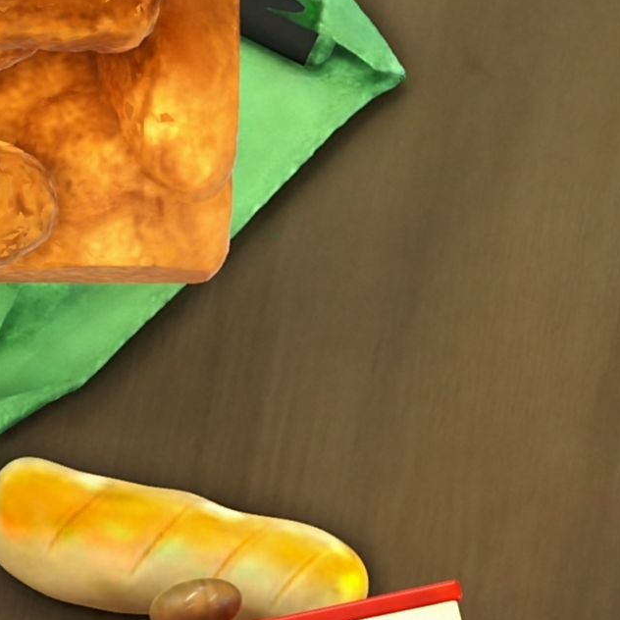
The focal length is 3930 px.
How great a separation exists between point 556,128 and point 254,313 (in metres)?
0.099

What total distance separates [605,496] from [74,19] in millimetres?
246

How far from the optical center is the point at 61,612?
3.335ft

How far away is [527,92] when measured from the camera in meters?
1.072

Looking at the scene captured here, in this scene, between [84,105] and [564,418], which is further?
[564,418]

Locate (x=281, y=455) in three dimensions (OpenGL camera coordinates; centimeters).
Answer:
(-0.8, -3.8, -103.5)

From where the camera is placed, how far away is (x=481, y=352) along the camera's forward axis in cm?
104.8

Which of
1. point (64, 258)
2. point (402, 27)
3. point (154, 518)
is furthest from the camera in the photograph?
point (402, 27)

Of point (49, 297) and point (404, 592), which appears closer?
point (404, 592)

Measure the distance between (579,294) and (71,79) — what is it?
20.5 cm

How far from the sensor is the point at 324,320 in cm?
104.7

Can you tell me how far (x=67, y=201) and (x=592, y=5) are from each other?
23.9 centimetres

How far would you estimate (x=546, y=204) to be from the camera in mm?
1063

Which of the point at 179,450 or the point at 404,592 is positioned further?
the point at 179,450

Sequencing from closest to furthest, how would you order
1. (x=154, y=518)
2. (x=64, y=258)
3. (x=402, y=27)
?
(x=64, y=258) → (x=154, y=518) → (x=402, y=27)

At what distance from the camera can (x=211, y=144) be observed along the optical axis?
2.910 feet

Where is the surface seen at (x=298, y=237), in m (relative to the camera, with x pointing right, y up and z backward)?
(-0.003, 0.019, -1.054)

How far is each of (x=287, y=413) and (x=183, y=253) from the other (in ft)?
0.487

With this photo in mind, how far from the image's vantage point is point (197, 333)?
3.423 ft

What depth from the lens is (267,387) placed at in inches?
40.95

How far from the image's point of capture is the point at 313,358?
3.424 ft

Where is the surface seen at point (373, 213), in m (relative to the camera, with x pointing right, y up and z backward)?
(0.017, 0.026, -1.058)
